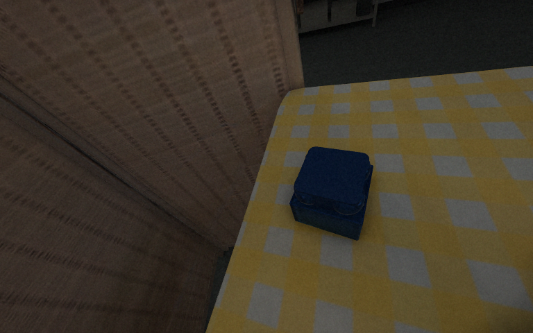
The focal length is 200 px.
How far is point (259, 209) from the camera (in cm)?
23.4
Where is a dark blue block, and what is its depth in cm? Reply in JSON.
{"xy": [323, 198], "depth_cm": 16.0}
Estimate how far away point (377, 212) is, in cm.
19.7
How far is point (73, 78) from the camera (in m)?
0.331
